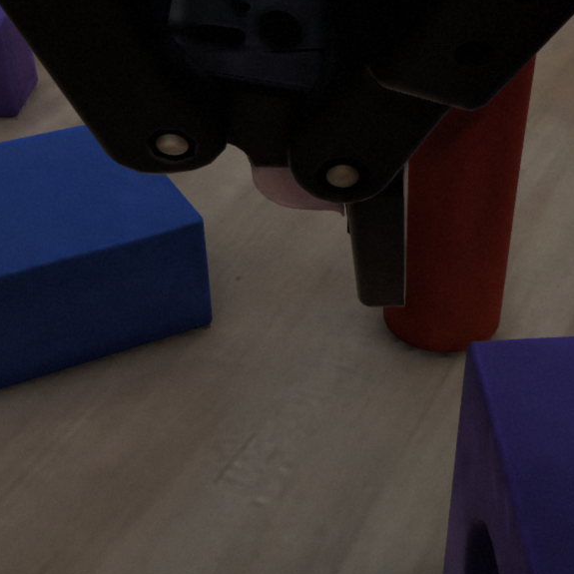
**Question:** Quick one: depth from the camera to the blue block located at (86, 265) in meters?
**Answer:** 0.298

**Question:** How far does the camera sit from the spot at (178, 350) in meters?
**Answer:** 0.321

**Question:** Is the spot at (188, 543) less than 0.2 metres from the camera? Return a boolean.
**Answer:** False

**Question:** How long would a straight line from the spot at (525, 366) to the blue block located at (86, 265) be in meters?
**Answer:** 0.149

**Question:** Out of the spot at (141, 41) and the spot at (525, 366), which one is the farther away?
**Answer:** spot at (525, 366)

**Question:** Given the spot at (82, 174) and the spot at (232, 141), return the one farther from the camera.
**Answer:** spot at (82, 174)

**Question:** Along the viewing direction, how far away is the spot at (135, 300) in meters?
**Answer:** 0.312

